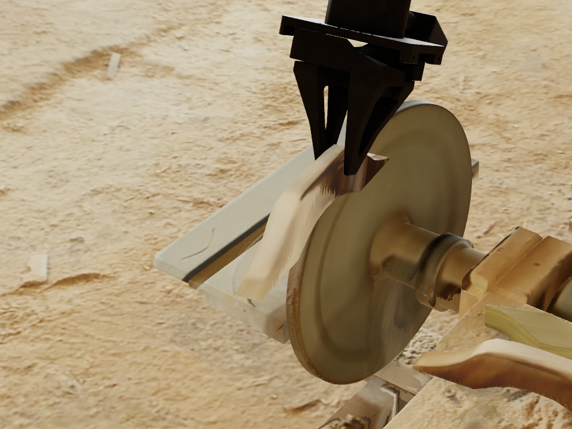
1. How far from the point at (344, 353) is the point at (336, 366) (mm)? Just the number.
14
2. How far from the point at (311, 352) is the point at (554, 363) (mm)? Just the number.
260
3. How far from the point at (303, 271) is the point at (496, 348) (mm)? Just the number.
194
4. Looking at this photo, what's the depth of the point at (554, 363) (mm)? Just the number.
875
5. Please compare the point at (496, 348) and the point at (224, 259) and say which is nearer to the camera.
point at (496, 348)
